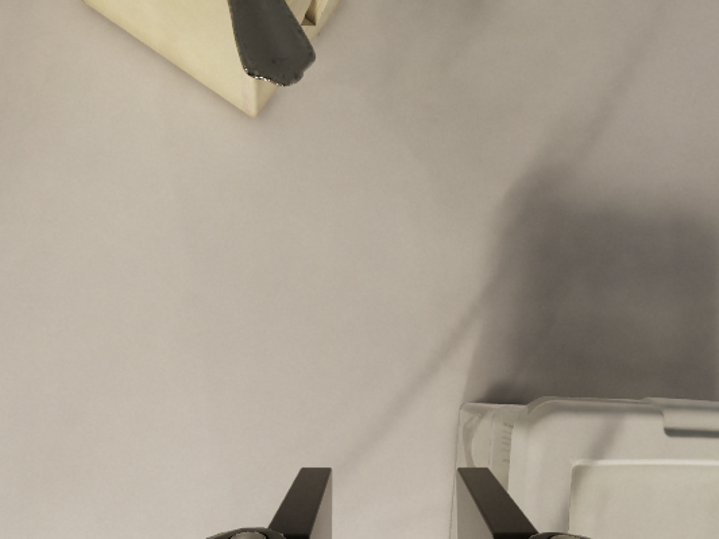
Query: From the point at (163, 294), how far is the point at (135, 34)?
1) 271 mm
2) 160 mm
Result: 2
Query: From the point at (340, 3), how far is the point at (573, 317)?
1) 286 mm
2) 179 mm
Result: 1
Query: From the point at (687, 120), how far is the point at (256, 139)?
1) 205 mm
2) 362 mm
3) 117 mm
Result: 2
Query: checking depth order, the point at (495, 297) or the point at (687, 120) nearer the camera?
1) the point at (687, 120)
2) the point at (495, 297)
Result: 2
Query: Please report the distance between the lens and the point at (340, 3).
1) 503 mm
2) 318 mm
3) 796 mm
4) 201 mm
Result: 2
Query: Say the depth of the point at (163, 294).
1) 278 mm
2) 419 mm
Result: 1
Query: distance camera the point at (256, 139)
1) 298 mm
2) 464 mm
Result: 1
